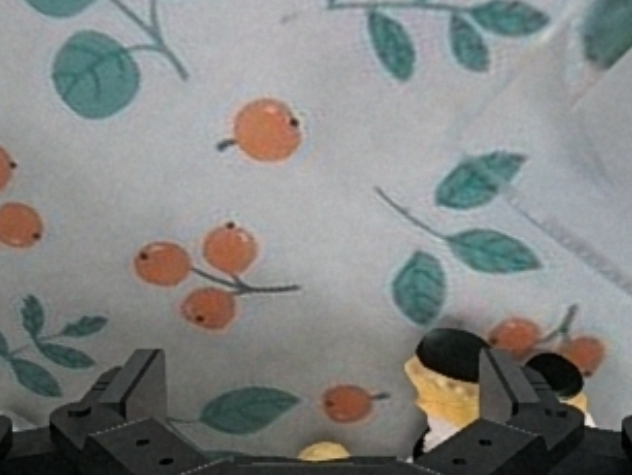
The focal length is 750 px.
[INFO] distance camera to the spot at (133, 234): 293 millimetres
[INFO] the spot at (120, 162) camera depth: 276 millimetres
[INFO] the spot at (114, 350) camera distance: 324 millimetres
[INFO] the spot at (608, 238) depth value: 285 millimetres
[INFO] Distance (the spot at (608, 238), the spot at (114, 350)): 208 millimetres
